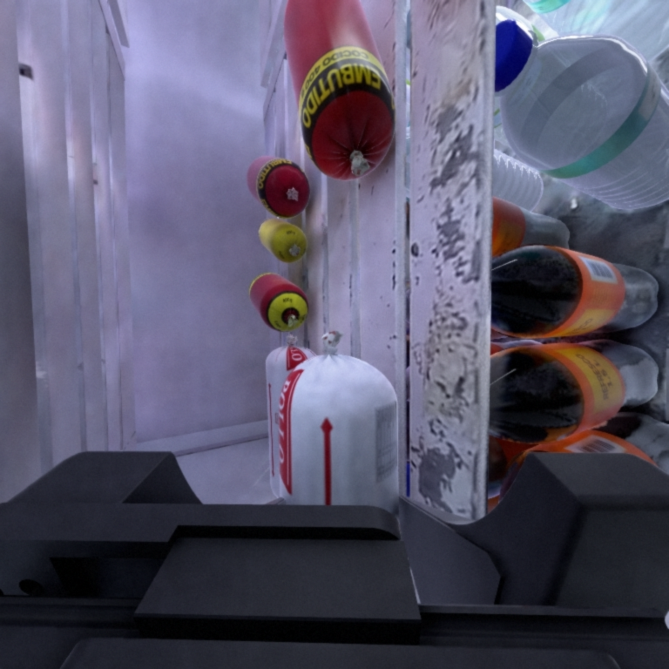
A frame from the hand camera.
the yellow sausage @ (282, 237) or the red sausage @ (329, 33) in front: The red sausage
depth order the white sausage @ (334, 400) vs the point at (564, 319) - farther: The point at (564, 319)
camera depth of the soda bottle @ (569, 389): 208 mm
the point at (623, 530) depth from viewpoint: 37 mm
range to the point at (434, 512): 94 mm
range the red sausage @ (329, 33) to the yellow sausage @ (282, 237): 178 mm
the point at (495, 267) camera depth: 208 mm
